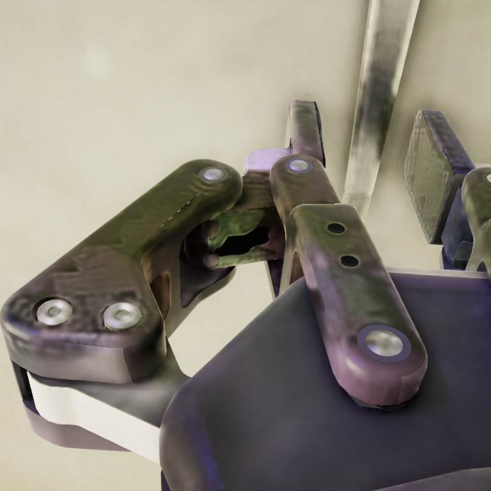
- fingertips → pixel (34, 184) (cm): 10.6
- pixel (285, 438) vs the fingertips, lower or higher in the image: lower
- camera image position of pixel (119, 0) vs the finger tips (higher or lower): higher
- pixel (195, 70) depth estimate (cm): 16.3
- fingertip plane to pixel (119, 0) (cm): 0.7
